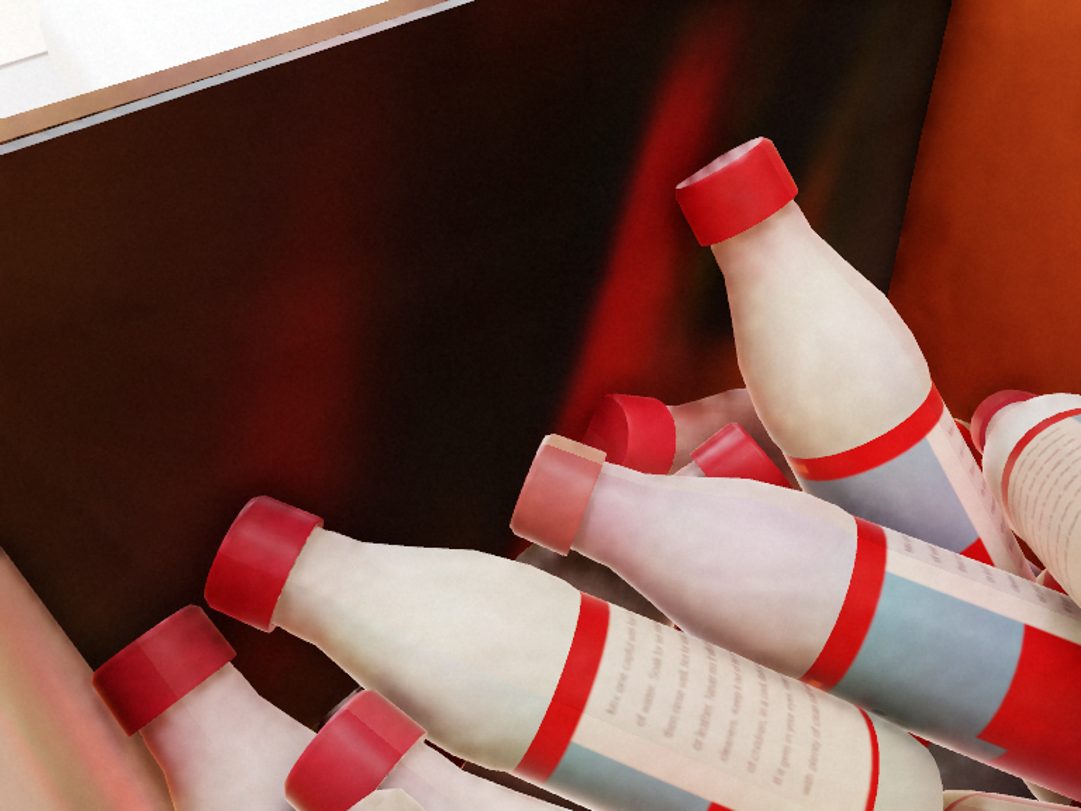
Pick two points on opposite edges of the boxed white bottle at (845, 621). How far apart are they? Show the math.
True size ≈ 3.7 cm
Edge pixels: (819, 688), (884, 526)
Apparent size = √((884 - 819)² + (688 - 526)²) = 175 px
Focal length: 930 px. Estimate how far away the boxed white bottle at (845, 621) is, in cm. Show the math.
Distance from the camera = focal length · true size / apparent size = 930 · 3.7 / 175 = 19.7 cm
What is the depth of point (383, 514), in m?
0.221
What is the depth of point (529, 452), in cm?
24.2
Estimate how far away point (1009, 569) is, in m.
0.225
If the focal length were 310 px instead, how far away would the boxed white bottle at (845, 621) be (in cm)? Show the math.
Distance from the camera = focal length · true size / apparent size = 310 · 3.7 / 175 = 6.6 cm
